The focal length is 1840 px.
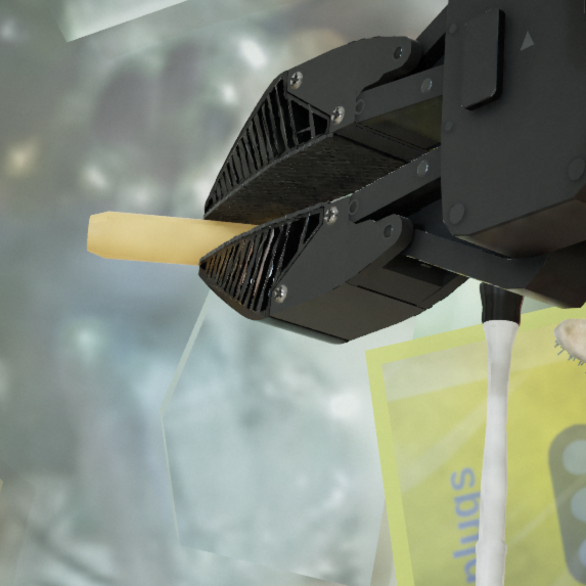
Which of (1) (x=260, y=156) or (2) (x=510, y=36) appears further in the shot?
(1) (x=260, y=156)

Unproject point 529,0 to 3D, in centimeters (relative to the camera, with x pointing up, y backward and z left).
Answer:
(6.2, -39.0, -5.0)

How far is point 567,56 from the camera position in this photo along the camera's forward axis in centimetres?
37.6

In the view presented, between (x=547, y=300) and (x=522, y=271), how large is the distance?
0.035 feet

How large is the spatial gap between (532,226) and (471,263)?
35mm

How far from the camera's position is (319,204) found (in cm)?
45.7

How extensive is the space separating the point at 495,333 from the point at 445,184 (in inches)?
6.44

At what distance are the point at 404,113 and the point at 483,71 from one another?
5.2cm

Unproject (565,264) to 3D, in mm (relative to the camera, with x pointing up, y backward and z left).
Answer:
(6, -395, -58)

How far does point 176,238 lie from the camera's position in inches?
19.98

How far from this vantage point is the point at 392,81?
1.484 ft

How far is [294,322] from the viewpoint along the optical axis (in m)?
0.466

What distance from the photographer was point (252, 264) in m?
0.476

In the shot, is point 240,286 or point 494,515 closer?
point 240,286

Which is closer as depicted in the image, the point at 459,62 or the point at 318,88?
the point at 459,62

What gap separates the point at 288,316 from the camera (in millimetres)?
462

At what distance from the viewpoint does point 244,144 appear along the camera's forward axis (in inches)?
19.56

